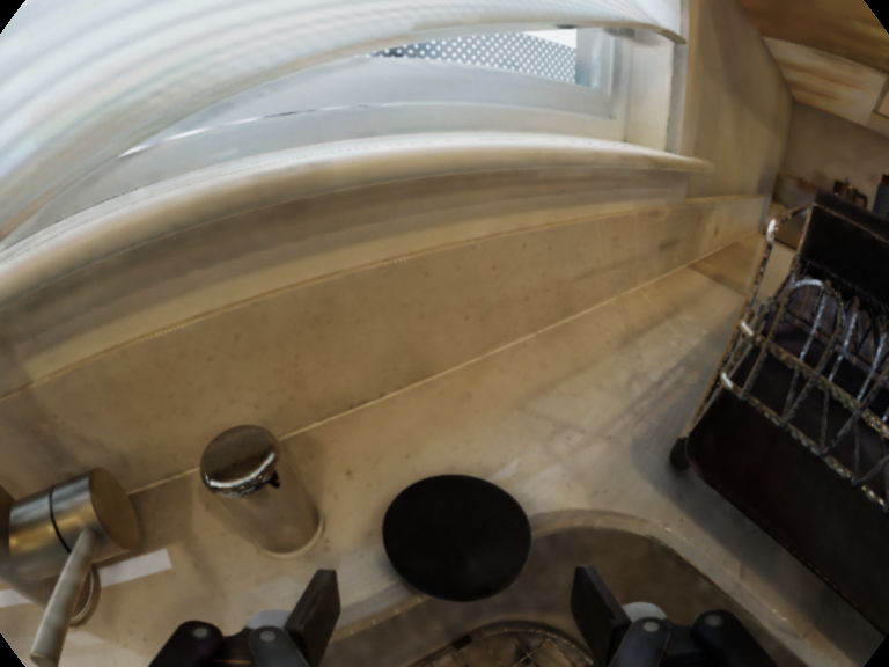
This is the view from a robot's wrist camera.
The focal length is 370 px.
Question: Looking down the gripper's axis, how far ahead of the tips is the sink stopper in inches? Roughly is fine.
Answer: Roughly 1 in

Question: how far is the metal sink grid off the gripper line vertically in the hand cam
(Unit: inches) Roughly is fine.
Answer: 8 in down

Question: Does the ray from the fingers go within 1 in of the point at <340, 489>? Reply YES or NO.
Answer: NO

Question: How far am I from the point at <380, 166>, measured at the fingertips in inches? Roughly is fine.
Answer: Roughly 7 in

Question: The metal sink grid: still ahead of the fingertips after they advance 10 in in the direction they face? Reply YES or NO.
Answer: NO

Question: For alignment with the sink stopper, is a left correction of the hand required? Reply YES or NO.
Answer: NO

